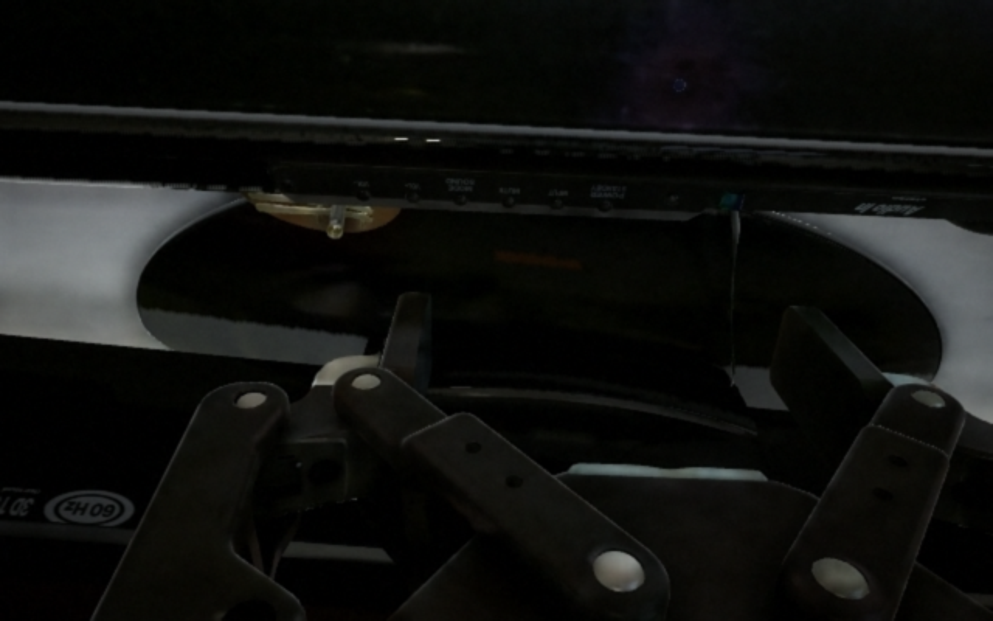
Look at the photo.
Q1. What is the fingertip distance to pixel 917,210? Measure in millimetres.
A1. I estimate 90 mm.

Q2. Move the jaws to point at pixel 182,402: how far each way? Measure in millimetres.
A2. Approximately 157 mm left and 79 mm down.

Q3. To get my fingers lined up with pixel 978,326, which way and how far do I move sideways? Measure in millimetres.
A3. Just about 212 mm right.

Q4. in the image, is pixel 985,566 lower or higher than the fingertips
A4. In the image, pixel 985,566 appears lower than the fingertips.

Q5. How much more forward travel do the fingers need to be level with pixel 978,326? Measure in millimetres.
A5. Close to 135 mm.

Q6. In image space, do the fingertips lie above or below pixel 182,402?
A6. The fingertips appear above pixel 182,402 in the picture.

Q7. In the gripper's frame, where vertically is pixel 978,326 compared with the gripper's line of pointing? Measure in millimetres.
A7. 77 mm down in the tool frame.

